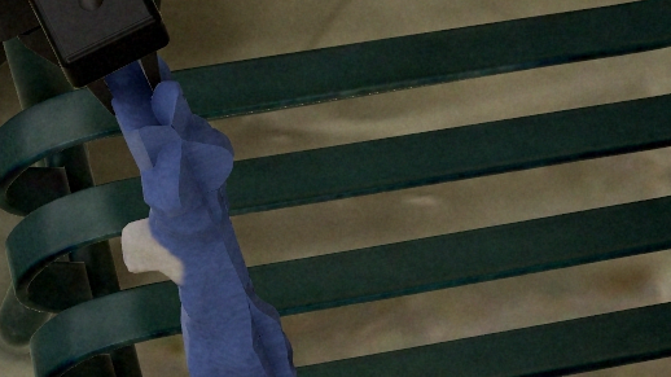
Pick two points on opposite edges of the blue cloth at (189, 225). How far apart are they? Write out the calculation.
Real span ~ 4.7 cm
Edge pixels: (121, 246), (229, 214)
Span in the image = sqrt((229 - 121)**2 + (246 - 214)**2) = 113 px
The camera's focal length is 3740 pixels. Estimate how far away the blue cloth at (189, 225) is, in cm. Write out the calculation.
Distance = focal length * real span / span in the image = 3740 * 4.7 / 113 = 155.6 cm
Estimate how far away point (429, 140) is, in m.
2.099
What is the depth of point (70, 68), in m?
1.395
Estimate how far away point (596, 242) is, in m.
2.085
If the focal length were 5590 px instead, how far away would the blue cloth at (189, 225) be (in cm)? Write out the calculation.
Distance = focal length * real span / span in the image = 5590 * 4.7 / 113 = 232.5 cm
